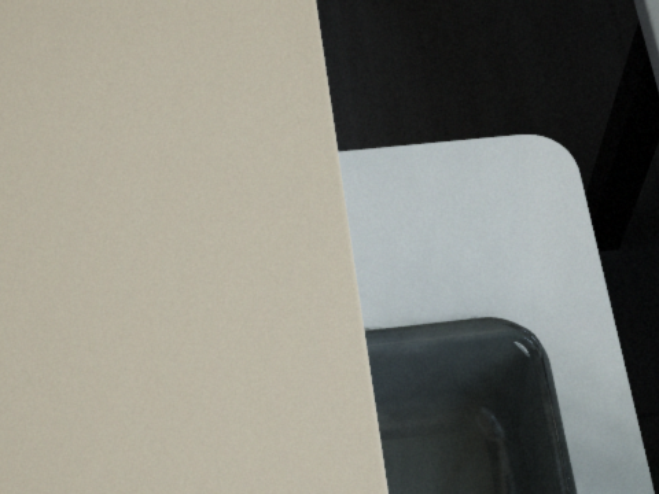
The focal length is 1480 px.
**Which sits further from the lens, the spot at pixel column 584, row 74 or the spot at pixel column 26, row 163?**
the spot at pixel column 584, row 74

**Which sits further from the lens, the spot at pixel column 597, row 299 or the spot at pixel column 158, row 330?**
the spot at pixel column 597, row 299

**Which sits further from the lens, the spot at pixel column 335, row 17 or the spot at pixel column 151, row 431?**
the spot at pixel column 335, row 17

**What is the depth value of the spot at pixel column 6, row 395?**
0.357 m

